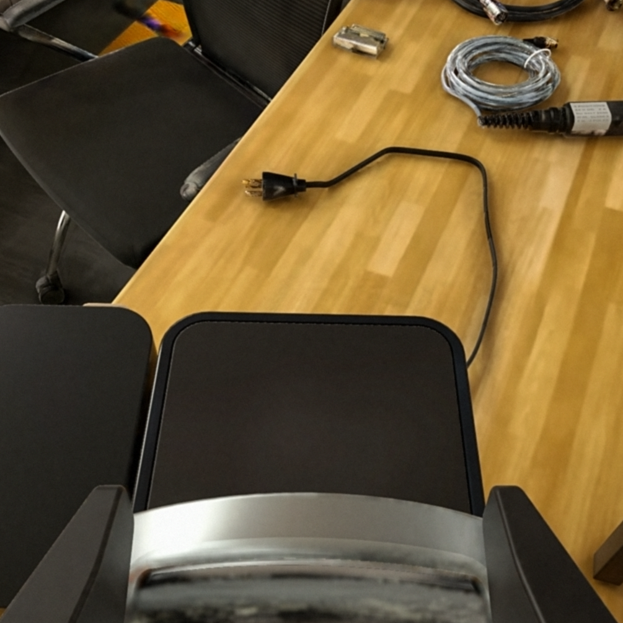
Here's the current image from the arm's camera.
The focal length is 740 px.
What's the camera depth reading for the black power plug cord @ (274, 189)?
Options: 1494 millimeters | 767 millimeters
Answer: 767 millimeters
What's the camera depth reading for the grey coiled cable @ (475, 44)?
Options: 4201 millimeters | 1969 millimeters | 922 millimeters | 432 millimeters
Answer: 922 millimeters
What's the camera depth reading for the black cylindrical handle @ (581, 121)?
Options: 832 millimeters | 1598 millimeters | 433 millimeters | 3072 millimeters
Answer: 832 millimeters
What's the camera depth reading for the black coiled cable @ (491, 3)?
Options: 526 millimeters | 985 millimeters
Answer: 985 millimeters
